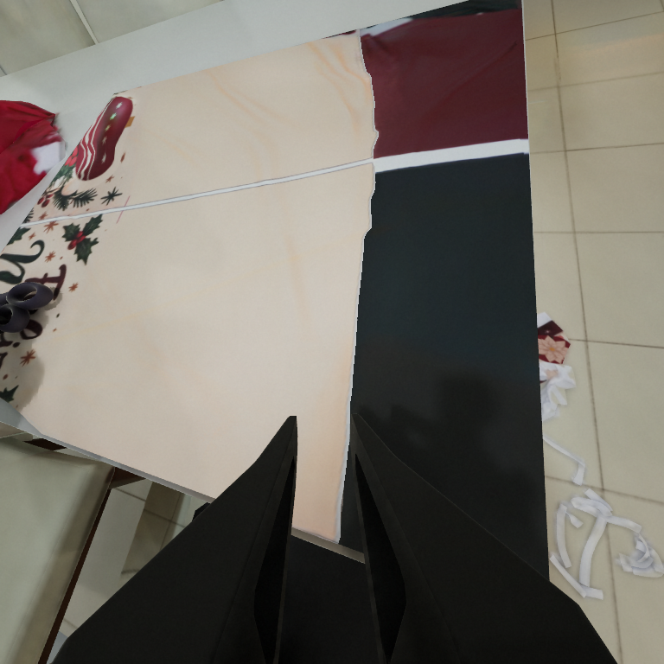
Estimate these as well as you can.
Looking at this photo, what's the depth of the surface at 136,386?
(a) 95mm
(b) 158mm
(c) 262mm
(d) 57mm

(c)

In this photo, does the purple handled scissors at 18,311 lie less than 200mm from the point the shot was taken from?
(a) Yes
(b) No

(b)

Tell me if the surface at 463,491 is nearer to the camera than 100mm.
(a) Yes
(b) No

(b)

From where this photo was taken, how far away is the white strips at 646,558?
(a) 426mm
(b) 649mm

(b)

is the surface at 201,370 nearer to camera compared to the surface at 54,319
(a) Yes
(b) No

(a)

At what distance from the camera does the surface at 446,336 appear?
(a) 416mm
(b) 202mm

(b)

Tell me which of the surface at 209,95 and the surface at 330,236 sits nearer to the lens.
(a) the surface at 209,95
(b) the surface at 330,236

(b)

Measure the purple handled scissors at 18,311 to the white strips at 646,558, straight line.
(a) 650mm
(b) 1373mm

(b)

